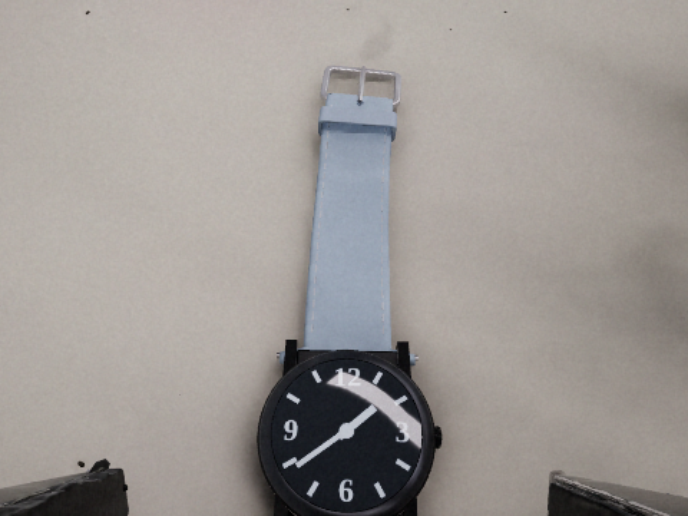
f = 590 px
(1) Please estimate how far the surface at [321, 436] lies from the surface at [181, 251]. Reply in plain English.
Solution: Best guess: 6.3cm.
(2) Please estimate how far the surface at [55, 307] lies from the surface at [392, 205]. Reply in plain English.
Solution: Best guess: 8.9cm.
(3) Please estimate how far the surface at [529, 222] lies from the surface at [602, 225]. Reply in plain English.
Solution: Best guess: 1.9cm.
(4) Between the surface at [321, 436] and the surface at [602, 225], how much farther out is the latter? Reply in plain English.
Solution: The surface at [602, 225] is 3.9cm farther back.
